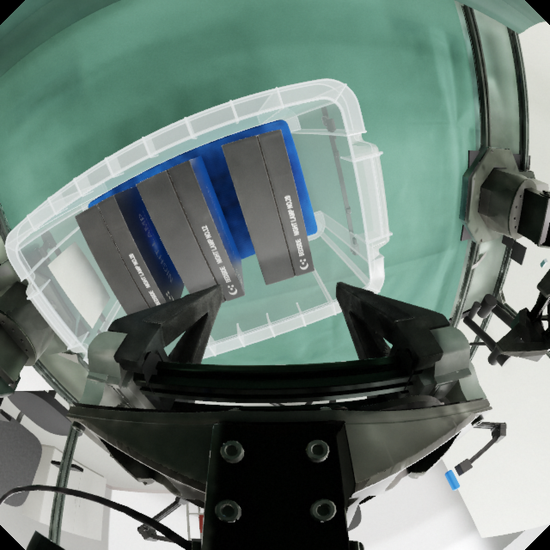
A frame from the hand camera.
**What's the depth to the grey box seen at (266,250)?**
24.0 cm.

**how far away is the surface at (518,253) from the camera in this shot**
40.8 cm.

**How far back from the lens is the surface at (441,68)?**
25.0 cm.

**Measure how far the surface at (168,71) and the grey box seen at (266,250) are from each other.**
25.2 cm.

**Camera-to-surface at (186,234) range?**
21.6 cm.

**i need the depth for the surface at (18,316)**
24.2 cm.

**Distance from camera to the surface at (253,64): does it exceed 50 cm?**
No.

